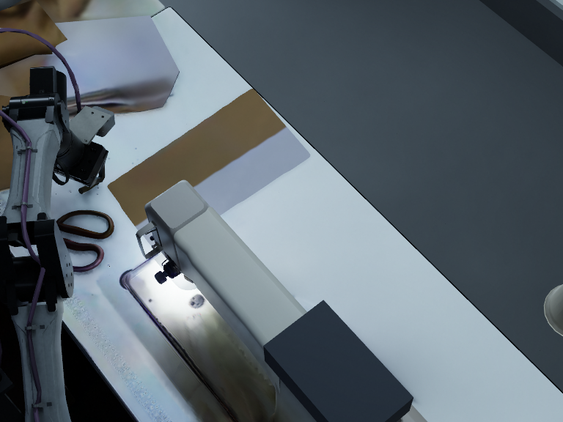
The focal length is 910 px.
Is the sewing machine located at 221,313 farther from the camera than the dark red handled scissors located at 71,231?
no

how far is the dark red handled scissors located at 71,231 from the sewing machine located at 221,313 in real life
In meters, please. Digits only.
0.39

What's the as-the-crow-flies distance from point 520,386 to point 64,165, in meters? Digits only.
0.79

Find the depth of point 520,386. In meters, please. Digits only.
1.43

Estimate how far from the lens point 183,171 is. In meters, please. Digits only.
1.64

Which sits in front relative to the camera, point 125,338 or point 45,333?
point 45,333

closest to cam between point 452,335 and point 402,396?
point 402,396

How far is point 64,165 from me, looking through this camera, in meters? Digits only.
1.41

